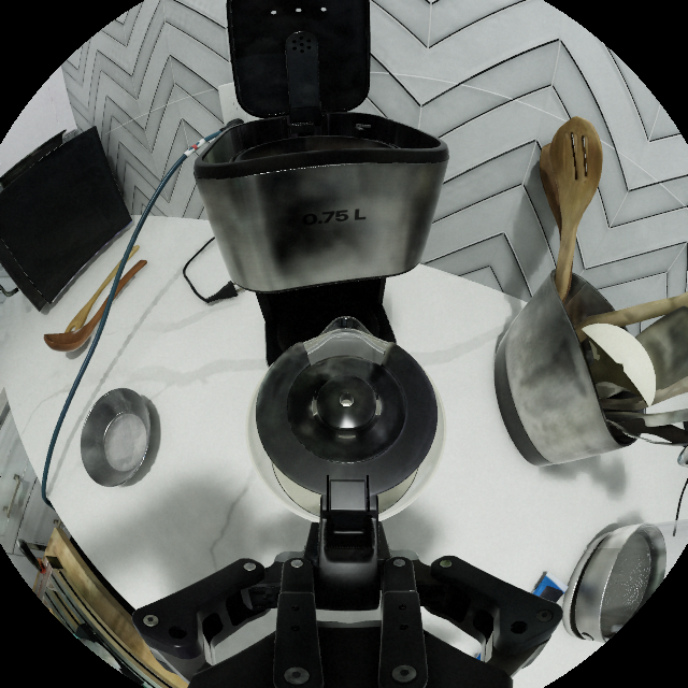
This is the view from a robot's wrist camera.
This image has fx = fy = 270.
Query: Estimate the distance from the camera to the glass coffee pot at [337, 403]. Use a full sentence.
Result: The z-distance from the camera to the glass coffee pot at [337, 403] is 13.0 cm.
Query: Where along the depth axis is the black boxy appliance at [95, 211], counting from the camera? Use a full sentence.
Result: The black boxy appliance at [95, 211] sits 43.9 cm from the camera.
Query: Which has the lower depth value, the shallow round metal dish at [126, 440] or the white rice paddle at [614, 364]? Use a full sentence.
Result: Of the shallow round metal dish at [126, 440] and the white rice paddle at [614, 364], the shallower in depth is the white rice paddle.
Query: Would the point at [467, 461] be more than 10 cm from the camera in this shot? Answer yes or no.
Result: yes
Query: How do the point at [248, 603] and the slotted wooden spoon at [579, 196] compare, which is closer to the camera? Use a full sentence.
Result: Of the point at [248, 603] and the slotted wooden spoon at [579, 196], the one in front from the camera's view is the point at [248, 603].
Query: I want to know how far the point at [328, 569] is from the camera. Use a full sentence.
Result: The estimated depth of the point at [328, 569] from the camera is 9.0 cm.
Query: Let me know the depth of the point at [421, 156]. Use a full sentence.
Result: The point at [421, 156] has a depth from the camera of 10.2 cm.
